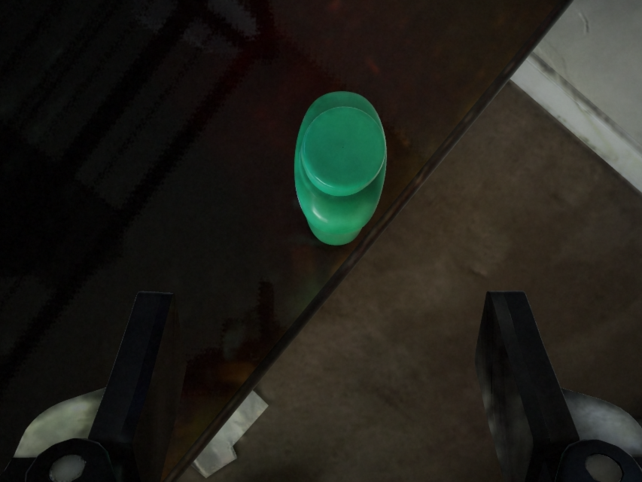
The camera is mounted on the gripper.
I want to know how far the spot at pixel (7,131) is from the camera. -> 0.273 m
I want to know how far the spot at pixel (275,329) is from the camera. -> 0.270 m
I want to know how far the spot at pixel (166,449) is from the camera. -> 0.128 m
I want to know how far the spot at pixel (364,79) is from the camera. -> 0.275 m
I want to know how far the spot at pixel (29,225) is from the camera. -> 0.272 m
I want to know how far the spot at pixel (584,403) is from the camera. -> 0.115 m
